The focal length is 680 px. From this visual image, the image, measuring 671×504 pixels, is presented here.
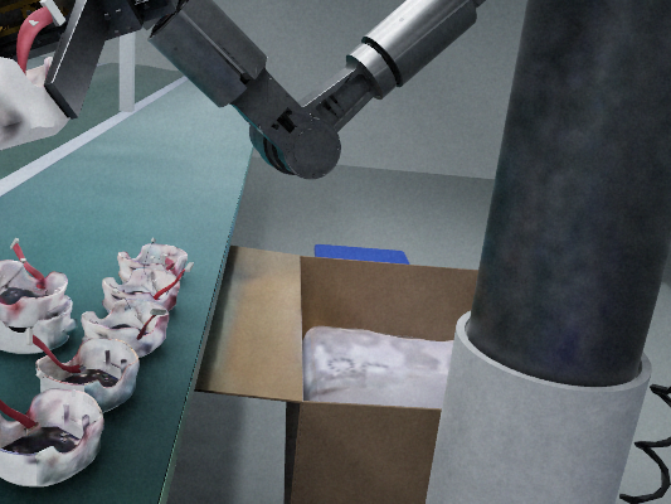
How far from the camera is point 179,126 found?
208.8cm

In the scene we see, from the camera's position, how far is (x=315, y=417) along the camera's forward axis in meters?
0.864

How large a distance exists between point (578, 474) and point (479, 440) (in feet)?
0.254

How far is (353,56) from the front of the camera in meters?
0.781

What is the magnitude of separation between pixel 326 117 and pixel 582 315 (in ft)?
1.353

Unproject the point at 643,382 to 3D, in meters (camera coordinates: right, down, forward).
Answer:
(0.235, 0.099, 0.514)

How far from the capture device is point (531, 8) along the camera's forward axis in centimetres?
47.7

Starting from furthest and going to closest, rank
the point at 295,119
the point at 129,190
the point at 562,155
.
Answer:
the point at 129,190 → the point at 295,119 → the point at 562,155

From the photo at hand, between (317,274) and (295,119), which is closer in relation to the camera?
(295,119)

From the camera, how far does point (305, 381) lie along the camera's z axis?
1.045 metres

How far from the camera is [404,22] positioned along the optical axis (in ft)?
2.546

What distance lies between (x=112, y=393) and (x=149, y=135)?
140.1cm

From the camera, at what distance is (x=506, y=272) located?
50.8cm

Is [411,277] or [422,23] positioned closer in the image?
[422,23]

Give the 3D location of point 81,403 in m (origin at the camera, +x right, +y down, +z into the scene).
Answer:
(-0.208, 0.124, 0.562)

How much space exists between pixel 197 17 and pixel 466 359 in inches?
15.36

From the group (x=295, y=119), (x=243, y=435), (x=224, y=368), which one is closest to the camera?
(x=295, y=119)

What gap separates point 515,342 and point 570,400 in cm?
5.7

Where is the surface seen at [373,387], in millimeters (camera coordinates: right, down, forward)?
(55, 195, 981)

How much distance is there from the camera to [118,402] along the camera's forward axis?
0.617 metres

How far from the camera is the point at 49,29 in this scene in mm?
437

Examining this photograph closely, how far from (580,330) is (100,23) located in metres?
0.381

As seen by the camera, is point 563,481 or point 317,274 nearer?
point 563,481
